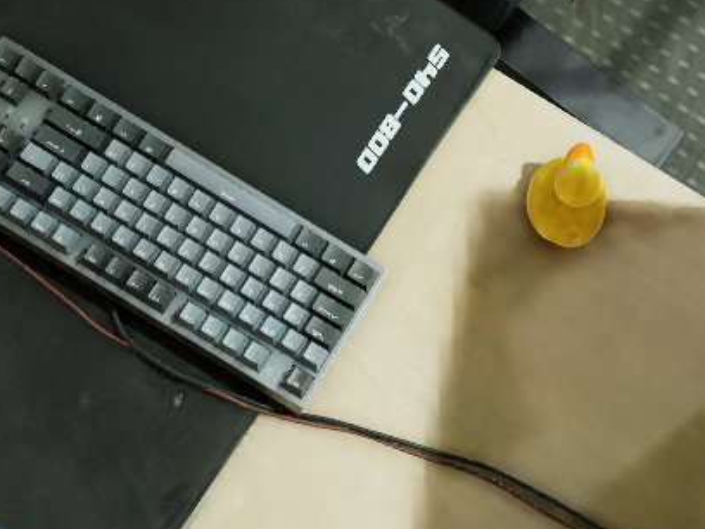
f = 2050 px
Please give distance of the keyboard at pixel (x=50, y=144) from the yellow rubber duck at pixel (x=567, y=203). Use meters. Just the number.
0.40

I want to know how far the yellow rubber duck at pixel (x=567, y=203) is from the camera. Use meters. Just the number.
1.60

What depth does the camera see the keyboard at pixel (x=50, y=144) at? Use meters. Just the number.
1.58

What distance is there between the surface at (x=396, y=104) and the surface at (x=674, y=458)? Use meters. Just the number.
0.36

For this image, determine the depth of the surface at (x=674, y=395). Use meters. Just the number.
1.61

